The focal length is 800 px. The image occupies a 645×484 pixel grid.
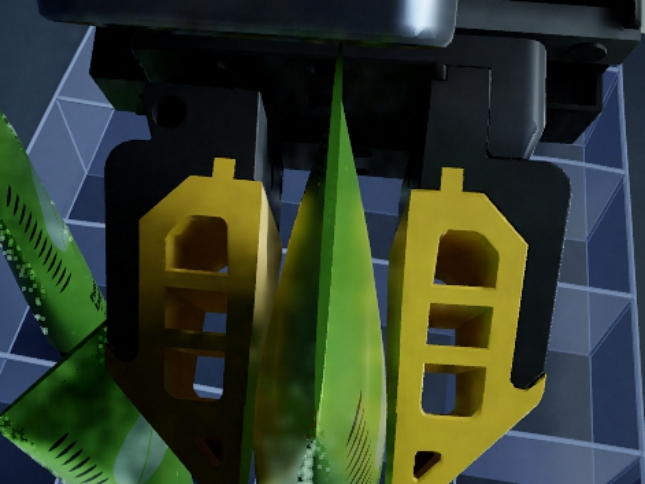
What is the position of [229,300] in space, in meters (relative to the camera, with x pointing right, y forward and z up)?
(-0.016, 0.137, -0.010)

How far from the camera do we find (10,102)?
331mm

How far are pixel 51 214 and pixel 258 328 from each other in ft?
0.495

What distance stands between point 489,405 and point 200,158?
6.5 centimetres

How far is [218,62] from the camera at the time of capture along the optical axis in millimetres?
139

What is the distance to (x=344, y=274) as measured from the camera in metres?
0.088

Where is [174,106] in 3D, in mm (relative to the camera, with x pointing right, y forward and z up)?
(-26, 141, 24)

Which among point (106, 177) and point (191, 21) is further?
point (106, 177)

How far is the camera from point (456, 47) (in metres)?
0.132

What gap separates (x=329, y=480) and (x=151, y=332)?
5.5cm

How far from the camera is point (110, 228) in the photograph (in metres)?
0.136

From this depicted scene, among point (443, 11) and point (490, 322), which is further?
point (490, 322)

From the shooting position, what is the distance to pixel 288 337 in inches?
3.55

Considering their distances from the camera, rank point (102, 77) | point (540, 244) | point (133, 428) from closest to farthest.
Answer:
point (540, 244) → point (102, 77) → point (133, 428)

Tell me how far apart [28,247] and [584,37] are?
189 millimetres

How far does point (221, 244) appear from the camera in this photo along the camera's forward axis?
0.162 metres

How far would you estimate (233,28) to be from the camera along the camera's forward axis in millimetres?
74
